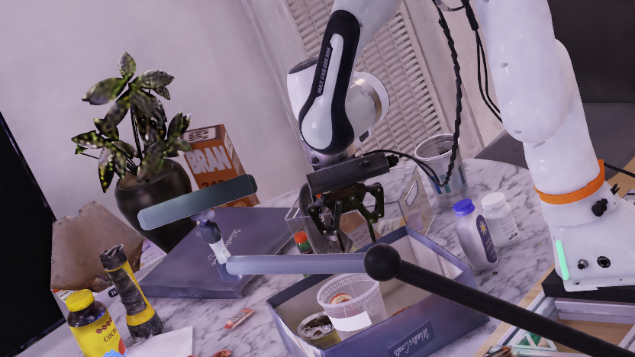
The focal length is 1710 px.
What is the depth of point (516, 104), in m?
2.645
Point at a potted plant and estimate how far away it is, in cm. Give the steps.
Pixel: (161, 180)
Edge pixels: (102, 188), (192, 113)
Apparent span = √((192 - 102)² + (188 - 113)²) = 117 px
Physical span ≈ 27.2 cm
Depth = focal length × physical span / apparent span = 1710 × 27.2 / 117 = 397.5 cm
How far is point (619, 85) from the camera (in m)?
4.301
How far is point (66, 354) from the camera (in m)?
3.850
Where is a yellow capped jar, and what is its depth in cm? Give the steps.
Pixel: (101, 349)
Edge pixels: (79, 346), (115, 328)
Apparent span = √((115 - 79)² + (346 - 328)²) = 40 px
Physical span ≈ 8.0 cm
Depth = focal length × physical span / apparent span = 1710 × 8.0 / 40 = 342.0 cm
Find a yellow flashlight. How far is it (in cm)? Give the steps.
Pixel: (144, 323)
Edge pixels: (113, 246), (149, 337)
Apparent span = √((149 - 113)² + (337 - 246)²) = 98 px
Physical span ≈ 20.0 cm
Depth = focal length × physical span / apparent span = 1710 × 20.0 / 98 = 349.0 cm
